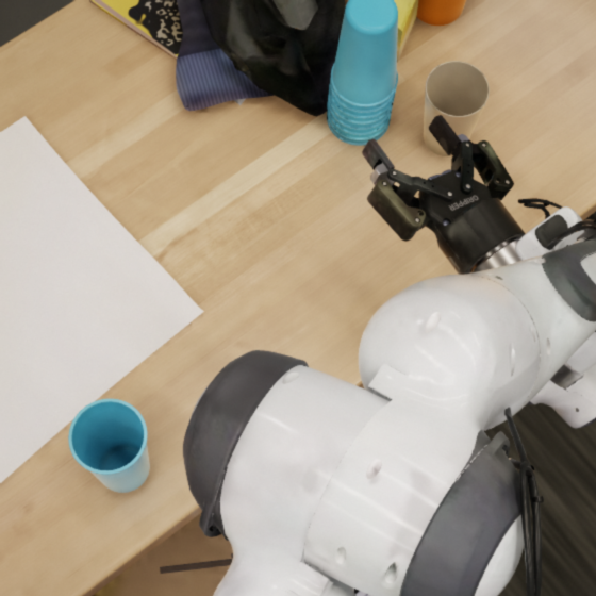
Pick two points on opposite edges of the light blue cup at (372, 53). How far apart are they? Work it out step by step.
True span ~ 6.7 cm
Edges: (336, 53), (396, 53)
Span in the image = 396 - 336 = 60 px
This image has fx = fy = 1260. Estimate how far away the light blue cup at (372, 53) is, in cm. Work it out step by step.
Depth = focal length * true span / span in the image = 1260 * 6.7 / 60 = 140.7 cm
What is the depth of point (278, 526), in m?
0.73
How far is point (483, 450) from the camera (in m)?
0.73
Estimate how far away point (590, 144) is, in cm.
151.7
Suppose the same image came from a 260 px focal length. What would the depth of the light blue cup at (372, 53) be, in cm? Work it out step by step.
Depth = focal length * true span / span in the image = 260 * 6.7 / 60 = 29.0 cm
